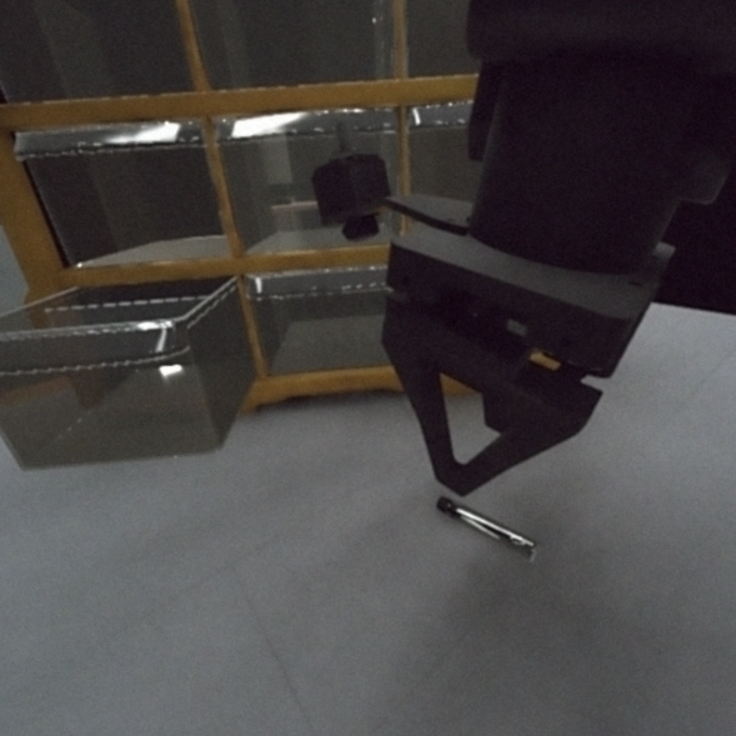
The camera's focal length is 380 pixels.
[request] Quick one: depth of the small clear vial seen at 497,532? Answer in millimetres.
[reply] 180
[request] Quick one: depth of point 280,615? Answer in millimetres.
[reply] 163
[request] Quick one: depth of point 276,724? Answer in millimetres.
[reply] 131
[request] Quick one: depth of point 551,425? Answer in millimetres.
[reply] 101
